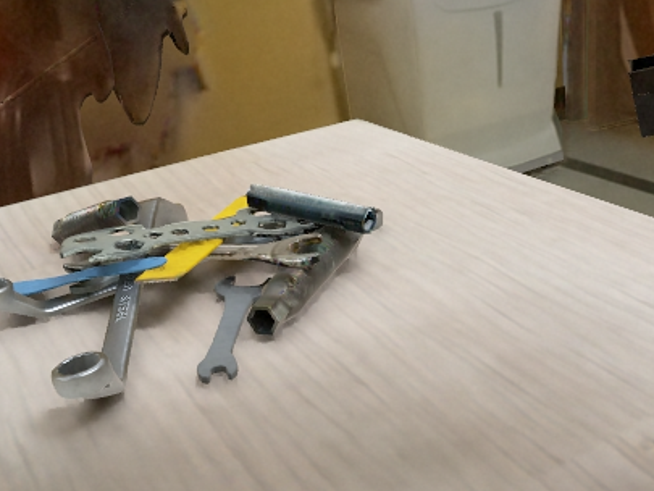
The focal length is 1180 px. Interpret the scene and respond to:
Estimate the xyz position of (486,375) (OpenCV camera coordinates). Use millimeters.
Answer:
(69, 56, 513)

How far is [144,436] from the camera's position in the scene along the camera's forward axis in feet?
1.603

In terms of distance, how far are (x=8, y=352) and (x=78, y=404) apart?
7.5cm

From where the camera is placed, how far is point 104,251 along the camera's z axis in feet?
1.963

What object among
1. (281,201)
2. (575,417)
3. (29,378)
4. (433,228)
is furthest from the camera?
(433,228)

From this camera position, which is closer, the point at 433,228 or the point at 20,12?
the point at 433,228

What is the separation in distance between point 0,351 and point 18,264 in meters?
0.120

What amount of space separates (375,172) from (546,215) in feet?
0.475

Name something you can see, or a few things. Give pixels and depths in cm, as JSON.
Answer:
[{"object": "grey open end wrench", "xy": [234, 312], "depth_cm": 58.7}, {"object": "silver ring wrench", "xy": [76, 372], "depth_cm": 50.2}, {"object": "grey tube", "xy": [307, 205], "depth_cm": 62.9}, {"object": "multi hole flat spanner", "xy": [167, 236], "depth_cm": 62.0}]

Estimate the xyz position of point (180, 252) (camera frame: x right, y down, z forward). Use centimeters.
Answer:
(-7.6, 0.4, 61.0)

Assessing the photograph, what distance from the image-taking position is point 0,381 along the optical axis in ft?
1.796

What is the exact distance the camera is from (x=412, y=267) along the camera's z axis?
2.077ft

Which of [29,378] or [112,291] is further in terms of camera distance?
[112,291]

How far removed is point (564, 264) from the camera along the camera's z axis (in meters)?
0.619

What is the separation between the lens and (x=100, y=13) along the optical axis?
195.1 cm

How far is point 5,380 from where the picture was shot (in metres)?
0.548

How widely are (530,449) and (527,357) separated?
7.7 cm

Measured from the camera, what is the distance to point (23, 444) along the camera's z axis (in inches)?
19.32
